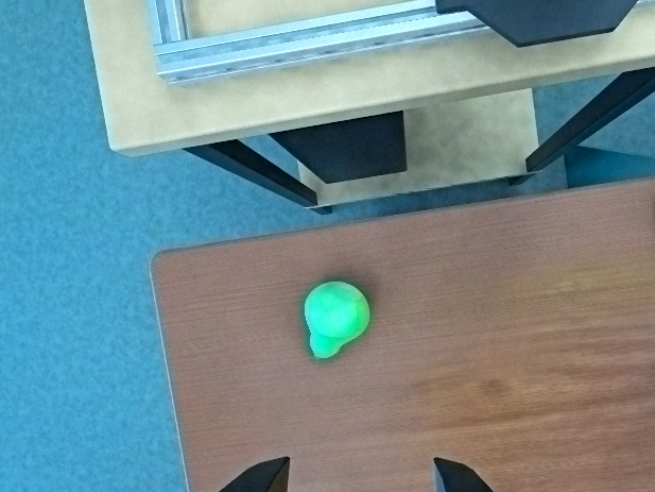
> Distance between the surface at column 200, row 477 and the surface at column 74, row 353 please
Tell me briefly.
Somewhere around 100.1 centimeters.
> How far away does the surface at column 74, row 353 sit from the point where this was shot? Tell me briefly.
112.5 centimeters.
> need distance the surface at column 620, row 446 to the green pear at column 335, row 320
Tell me briefly.
About 21.1 centimeters, straight-line.
> From where this photo was taken, how far away is the green pear at column 335, row 320? Tell me briefly.
It's roughly 23.4 centimeters from the lens.
> The surface at column 620, row 446 is how far from the camera? Tell me briefly.
Close to 23.0 centimeters.
> Determine whether the surface at column 200, row 477 is positioned farther from the camera than the surface at column 489, row 443. Reply YES or NO.
YES
> How far off is the surface at column 17, row 476 from whoever took this picture? Tell me briefly.
115.3 centimeters, roughly.
> Tell me the distance between the camera and the surface at column 312, row 138. Tell me briefly.
Maybe 54.8 centimeters.
